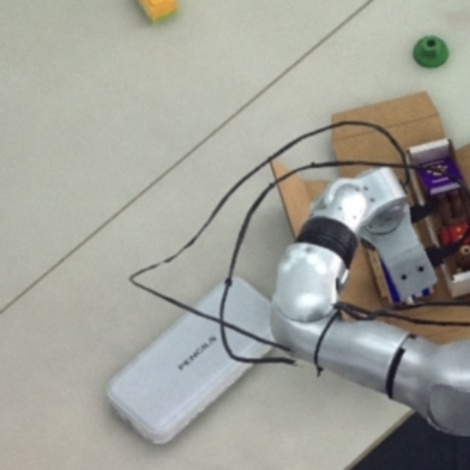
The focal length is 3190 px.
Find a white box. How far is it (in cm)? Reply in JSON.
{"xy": [155, 393], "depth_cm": 340.7}
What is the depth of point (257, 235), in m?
3.54
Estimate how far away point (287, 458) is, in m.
3.40
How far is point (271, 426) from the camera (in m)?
3.42
